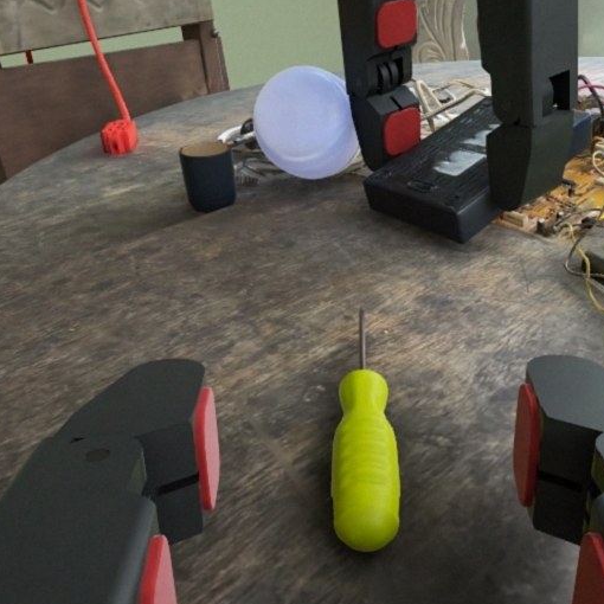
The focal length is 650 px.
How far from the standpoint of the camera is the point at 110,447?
0.543 feet

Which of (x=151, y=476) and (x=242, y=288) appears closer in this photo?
(x=151, y=476)

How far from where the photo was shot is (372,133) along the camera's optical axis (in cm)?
47.5

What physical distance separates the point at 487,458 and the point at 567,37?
0.24 metres

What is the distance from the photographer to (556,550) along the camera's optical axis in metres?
0.21

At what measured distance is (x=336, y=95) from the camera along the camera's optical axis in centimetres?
48.2

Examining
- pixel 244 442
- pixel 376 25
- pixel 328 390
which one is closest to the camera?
pixel 244 442

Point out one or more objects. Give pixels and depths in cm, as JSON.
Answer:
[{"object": "green screwdriver", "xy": [360, 492], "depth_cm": 20.6}, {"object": "orange circuit board", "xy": [602, 191], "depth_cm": 46.1}, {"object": "beige coiled cord", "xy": [424, 133], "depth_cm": 58.9}]

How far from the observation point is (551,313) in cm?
34.2

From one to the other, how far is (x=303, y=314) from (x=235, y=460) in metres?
0.12

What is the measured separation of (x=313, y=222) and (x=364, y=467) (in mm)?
282

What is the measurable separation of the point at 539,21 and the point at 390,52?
0.14 m

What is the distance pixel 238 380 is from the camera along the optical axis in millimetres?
305

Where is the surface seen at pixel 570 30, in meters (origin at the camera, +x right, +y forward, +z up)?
(0.144, 0.344, 0.145)

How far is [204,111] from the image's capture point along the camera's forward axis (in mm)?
833

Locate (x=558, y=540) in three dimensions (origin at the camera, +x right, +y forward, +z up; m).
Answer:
(0.087, 0.210, -0.081)

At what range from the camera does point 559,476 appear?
0.590 feet

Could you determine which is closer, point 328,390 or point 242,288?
point 328,390
